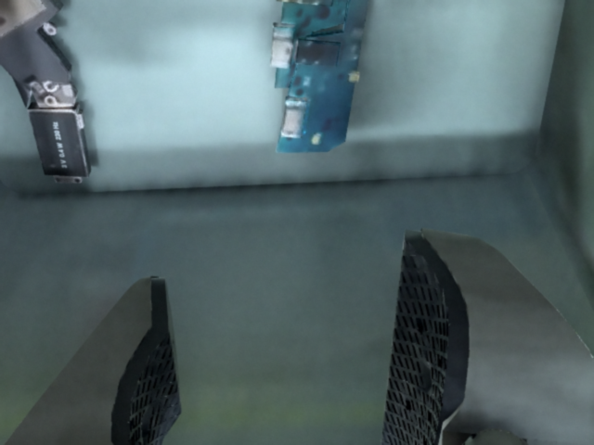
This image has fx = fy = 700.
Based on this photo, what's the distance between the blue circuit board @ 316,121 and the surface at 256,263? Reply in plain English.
The vector from the blue circuit board @ 316,121 to the surface at 256,263 has a length of 4.1cm.
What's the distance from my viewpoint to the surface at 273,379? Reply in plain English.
From the viewpoint of this photo, the surface at 273,379 is 15.4cm away.
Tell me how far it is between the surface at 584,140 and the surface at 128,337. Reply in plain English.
Straight-line distance, the surface at 584,140 to the surface at 128,337: 11.5cm.
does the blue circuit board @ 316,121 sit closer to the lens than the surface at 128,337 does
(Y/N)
N.
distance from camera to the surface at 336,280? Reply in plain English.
The camera is separated from the surface at 336,280 by 17.5cm.
